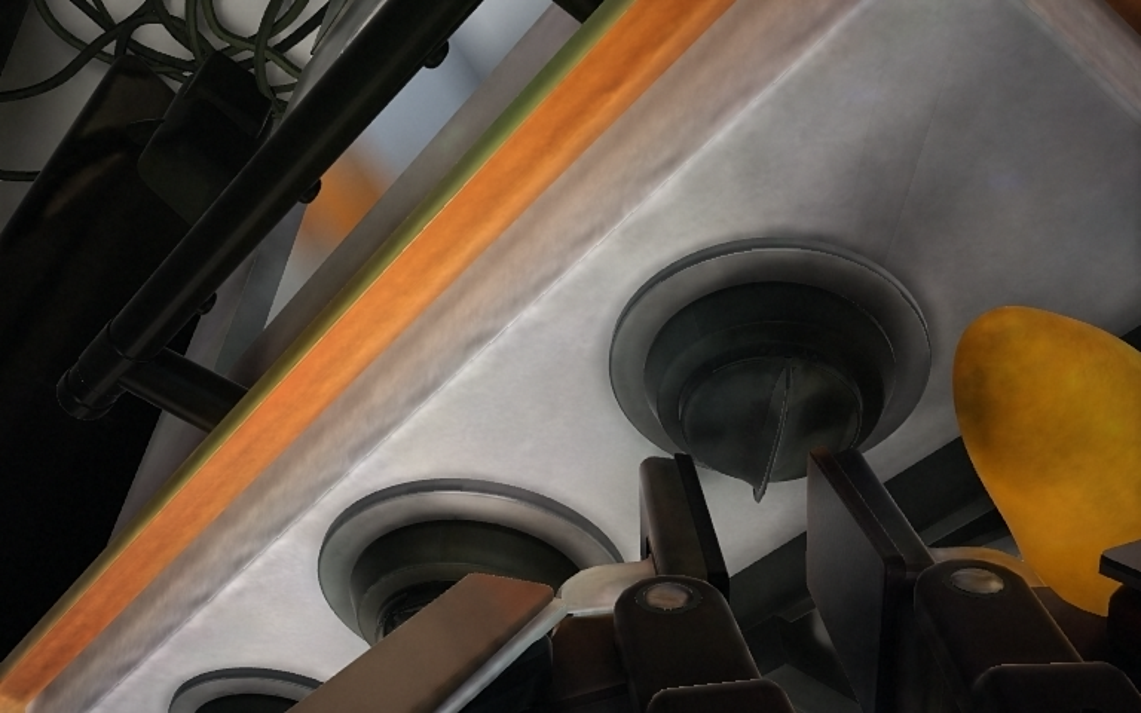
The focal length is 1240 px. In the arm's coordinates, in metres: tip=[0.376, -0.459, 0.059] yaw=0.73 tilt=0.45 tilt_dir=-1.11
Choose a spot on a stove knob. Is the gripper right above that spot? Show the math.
Stove knob: pixel (808, 346)
Spot straight below the gripper: (745, 426)
Offset right in the image ~ 0.009 m
Offset up in the image ~ 0.013 m
Image right, in the arm's axes = (cos(yaw), sin(yaw)) = (cos(0.73), sin(0.73)) = (0.745, 0.667)
Image up, in the arm's axes = (-sin(yaw), cos(yaw)) = (-0.667, 0.745)
Move = offset right * image right + offset up * image up = 0.009 * (0.745, 0.667) + 0.013 * (-0.667, 0.745) = (-0.002, 0.016) m
New position = tip + move = (0.376, -0.459) + (-0.002, 0.016) = (0.374, -0.443) m
Length of the move = sqrt((-0.002)**2 + 0.016**2) = 0.016 m
Lined up (within 0.02 m)? 0.016 < 0.02, so yes
